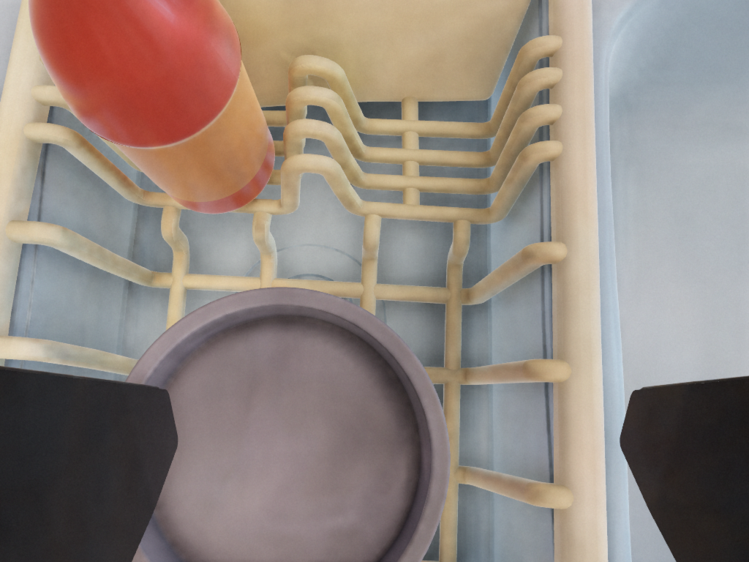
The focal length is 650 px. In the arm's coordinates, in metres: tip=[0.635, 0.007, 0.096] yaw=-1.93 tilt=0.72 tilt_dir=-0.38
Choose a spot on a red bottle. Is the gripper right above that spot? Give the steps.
Red bottle: at (167, 62)
Going straight down, the gripper lands at: (392, 411)
Error right in the image: about -0.038 m
Error up in the image: about 0.056 m
Image right, in the arm's axes = (cos(yaw), sin(yaw)) = (cos(-1.93), sin(-1.93)) = (-0.352, -0.936)
Image up, in the arm's axes = (-sin(yaw), cos(yaw)) = (0.936, -0.352)
Move = error right * image right + error up * image up = -0.038 * (-0.352, -0.936) + 0.056 * (0.936, -0.352) = (0.066, 0.016) m
Goal = tip + move = (0.635, 0.007) + (0.066, 0.016) = (0.701, 0.023) m
Length of the move = sqrt(0.066^2 + 0.016^2) = 0.068 m
Lined up (within 0.02 m)? 0.068 >= 0.02, so no
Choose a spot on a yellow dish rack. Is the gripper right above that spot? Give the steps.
Yellow dish rack: at (302, 70)
Going straight down, the gripper lands at: (392, 411)
Error right in the image: about -0.021 m
Error up in the image: about 0.082 m
Image right, in the arm's axes = (cos(yaw), sin(yaw)) = (cos(-1.93), sin(-1.93)) = (-0.352, -0.936)
Image up, in the arm's axes = (-sin(yaw), cos(yaw)) = (0.936, -0.352)
Move = error right * image right + error up * image up = -0.021 * (-0.352, -0.936) + 0.082 * (0.936, -0.352) = (0.084, -0.009) m
Goal = tip + move = (0.635, 0.007) + (0.084, -0.009) = (0.719, -0.002) m
Length of the move = sqrt(0.084^2 + (-0.009)^2) = 0.084 m
Lined up (within 0.02 m)? 0.084 >= 0.02, so no
